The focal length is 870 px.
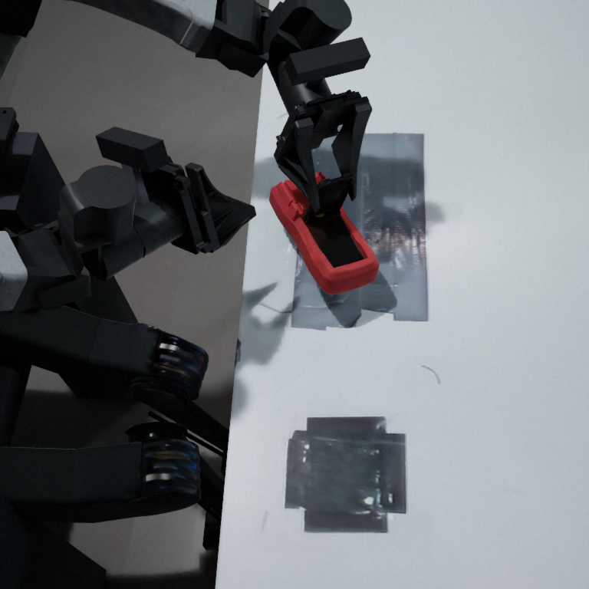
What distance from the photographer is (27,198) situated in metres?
1.28

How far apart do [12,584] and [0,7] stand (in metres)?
0.83

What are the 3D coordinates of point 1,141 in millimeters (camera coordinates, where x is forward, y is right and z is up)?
(1276, -432, 225)

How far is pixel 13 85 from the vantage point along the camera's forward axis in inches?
93.67

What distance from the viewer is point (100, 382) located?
144.4cm

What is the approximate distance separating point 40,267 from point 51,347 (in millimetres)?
572

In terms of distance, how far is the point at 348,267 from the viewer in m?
1.05

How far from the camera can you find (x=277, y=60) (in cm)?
102.3

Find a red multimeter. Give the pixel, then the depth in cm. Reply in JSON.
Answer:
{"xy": [333, 235], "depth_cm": 108.5}

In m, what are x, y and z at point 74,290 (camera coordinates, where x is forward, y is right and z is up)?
(0.867, -0.221, 0.004)

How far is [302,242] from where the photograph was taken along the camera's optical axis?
1080 millimetres

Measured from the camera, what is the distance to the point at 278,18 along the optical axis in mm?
991

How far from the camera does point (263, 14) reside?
1031mm

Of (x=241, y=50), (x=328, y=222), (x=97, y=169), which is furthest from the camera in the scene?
(x=328, y=222)

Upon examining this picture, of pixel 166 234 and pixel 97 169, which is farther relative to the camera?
pixel 166 234

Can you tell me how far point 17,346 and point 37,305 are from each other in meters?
0.59

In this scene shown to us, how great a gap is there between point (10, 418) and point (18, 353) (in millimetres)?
113

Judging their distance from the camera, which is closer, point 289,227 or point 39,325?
point 289,227
